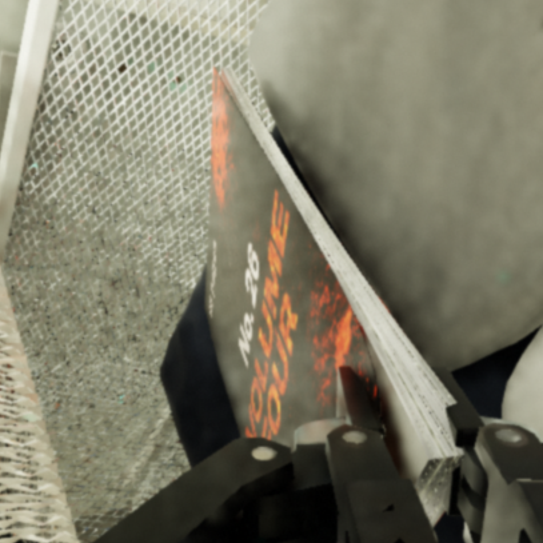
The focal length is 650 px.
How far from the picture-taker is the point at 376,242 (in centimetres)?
23.8

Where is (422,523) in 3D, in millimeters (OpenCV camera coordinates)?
(22, 37, 91)

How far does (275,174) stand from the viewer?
22.0 cm

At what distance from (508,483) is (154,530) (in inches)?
2.37

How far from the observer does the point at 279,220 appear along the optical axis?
0.220m

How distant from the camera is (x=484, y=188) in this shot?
0.612 ft

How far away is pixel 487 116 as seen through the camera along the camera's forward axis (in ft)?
0.593

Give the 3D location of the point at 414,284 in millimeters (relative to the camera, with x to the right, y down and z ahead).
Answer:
(49, 5, 222)

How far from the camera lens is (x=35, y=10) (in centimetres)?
29.6

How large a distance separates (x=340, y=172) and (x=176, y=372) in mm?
195

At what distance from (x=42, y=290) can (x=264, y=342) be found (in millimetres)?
254

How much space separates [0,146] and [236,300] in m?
0.165

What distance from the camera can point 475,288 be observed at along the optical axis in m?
0.198

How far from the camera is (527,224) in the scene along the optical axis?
17.9 cm

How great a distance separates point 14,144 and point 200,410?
169mm

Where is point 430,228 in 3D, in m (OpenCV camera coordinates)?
(0.050, -0.013, 0.208)

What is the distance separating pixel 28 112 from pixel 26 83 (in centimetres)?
1.5

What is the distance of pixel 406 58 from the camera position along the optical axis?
207 mm
